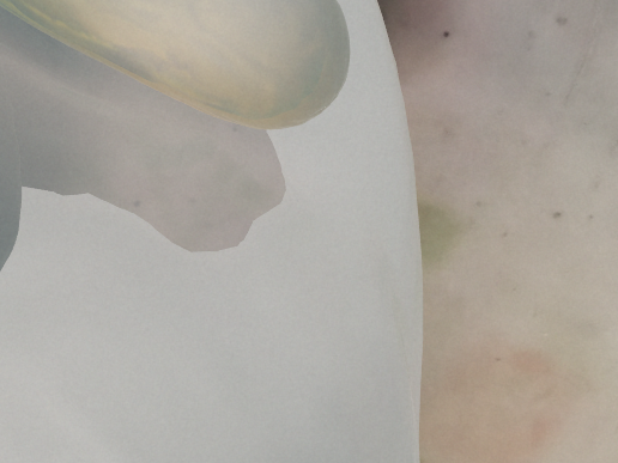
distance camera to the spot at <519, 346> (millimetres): 212
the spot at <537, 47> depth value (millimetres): 194
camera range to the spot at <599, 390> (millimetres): 213
